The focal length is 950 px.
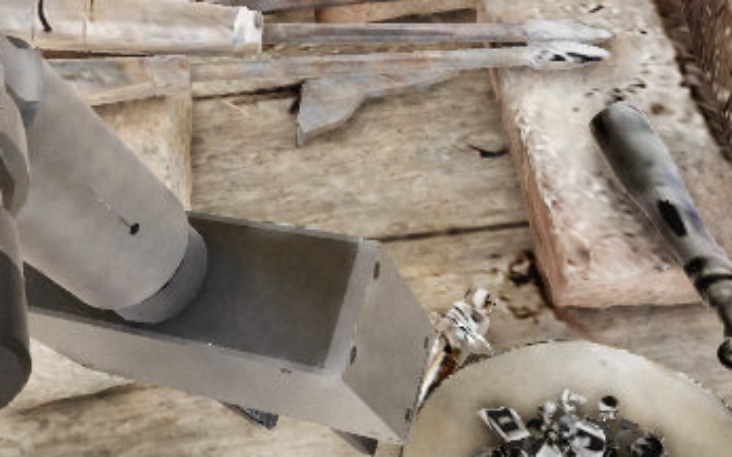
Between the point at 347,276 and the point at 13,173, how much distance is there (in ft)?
0.417

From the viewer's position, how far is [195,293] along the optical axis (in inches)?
11.61

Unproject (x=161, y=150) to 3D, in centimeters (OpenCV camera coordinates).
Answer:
(-11.1, -4.3, 50.9)

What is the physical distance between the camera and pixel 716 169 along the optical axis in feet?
1.736

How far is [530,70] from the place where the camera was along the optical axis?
0.551 m

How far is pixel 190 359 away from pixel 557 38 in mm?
332

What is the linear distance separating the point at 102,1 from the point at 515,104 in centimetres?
24.0

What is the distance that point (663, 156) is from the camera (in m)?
0.501

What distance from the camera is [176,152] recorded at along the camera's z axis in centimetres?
52.8

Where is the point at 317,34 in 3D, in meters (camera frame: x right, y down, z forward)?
(-0.028, -0.110, 0.533)

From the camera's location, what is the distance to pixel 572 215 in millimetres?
514

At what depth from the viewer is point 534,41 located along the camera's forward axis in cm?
55.1

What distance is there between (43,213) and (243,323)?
0.080m

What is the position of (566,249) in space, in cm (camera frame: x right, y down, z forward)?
(10.4, 1.0, 50.9)

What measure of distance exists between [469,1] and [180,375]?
382 millimetres

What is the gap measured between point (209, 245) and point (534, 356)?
26.4cm

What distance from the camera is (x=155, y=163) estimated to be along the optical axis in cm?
50.5

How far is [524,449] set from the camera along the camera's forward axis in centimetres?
51.0

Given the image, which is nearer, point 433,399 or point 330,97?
point 433,399
